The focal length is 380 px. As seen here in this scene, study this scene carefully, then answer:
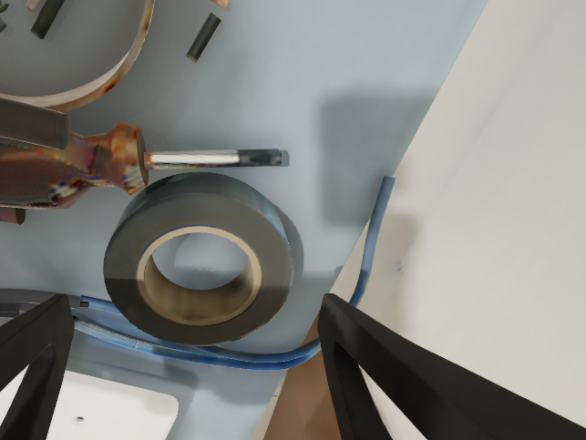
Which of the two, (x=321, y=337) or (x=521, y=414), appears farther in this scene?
(x=321, y=337)

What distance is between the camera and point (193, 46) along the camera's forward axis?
0.342 ft

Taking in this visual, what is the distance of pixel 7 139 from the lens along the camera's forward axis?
0.09 meters

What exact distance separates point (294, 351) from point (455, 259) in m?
0.29

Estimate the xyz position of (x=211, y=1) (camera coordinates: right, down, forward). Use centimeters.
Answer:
(-2.3, -5.8, 10.2)

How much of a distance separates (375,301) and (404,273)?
65 millimetres

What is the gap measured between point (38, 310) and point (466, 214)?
1.327ft

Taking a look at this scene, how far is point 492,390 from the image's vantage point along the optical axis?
0.225ft

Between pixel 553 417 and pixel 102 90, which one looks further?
pixel 102 90

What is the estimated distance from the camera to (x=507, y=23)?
432 millimetres

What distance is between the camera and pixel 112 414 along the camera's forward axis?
0.15 metres

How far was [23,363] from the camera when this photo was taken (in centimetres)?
7.4

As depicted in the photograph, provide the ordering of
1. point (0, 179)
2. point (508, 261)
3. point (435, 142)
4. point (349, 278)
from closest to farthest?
point (0, 179) → point (508, 261) → point (435, 142) → point (349, 278)

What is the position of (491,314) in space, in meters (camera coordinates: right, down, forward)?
(0.166, 0.084, 0.360)

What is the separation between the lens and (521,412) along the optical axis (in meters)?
0.06

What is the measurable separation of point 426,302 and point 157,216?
38.2 centimetres

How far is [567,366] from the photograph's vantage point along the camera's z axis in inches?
11.63

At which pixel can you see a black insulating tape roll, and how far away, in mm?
(159, 304), 126 mm
